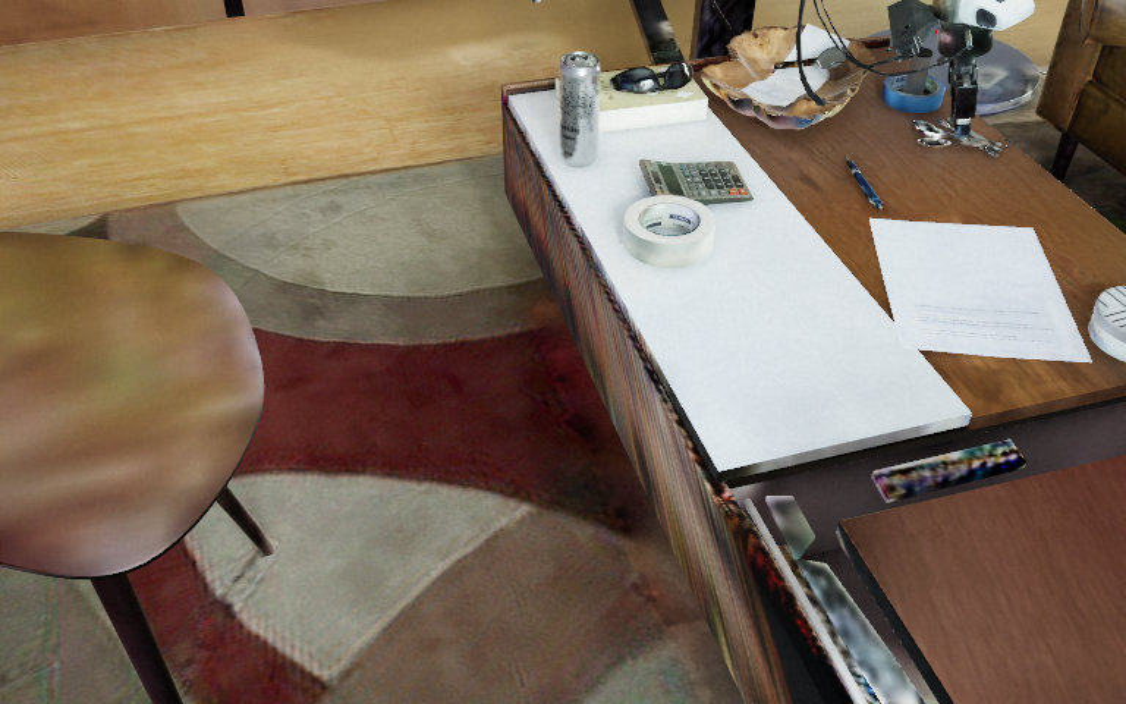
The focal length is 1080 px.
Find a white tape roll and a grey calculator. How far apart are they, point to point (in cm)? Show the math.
White tape roll: at (689, 217), depth ~ 140.3 cm
Grey calculator: at (704, 181), depth ~ 149.1 cm
Gap across the image ~ 6.9 cm
Depth gap = 149.1 - 140.3 = 8.8 cm
Distance = sqrt(gap across the image**2 + depth gap**2) = sqrt(6.9**2 + 8.8**2) = 11.2 cm
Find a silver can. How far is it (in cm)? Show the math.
Location: (581, 148)
Edges: (579, 51), (579, 168)
Span in the image = 168 - 51 = 117 px
Physical span ~ 16.1 cm
Distance = focal length * physical span / span in the image = 1080 * 16.1 / 117 = 148.6 cm
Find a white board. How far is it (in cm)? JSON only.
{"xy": [739, 321], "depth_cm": 127.2}
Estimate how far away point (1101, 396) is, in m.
1.199
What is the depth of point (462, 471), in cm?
163.9
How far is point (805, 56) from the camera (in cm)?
177.3
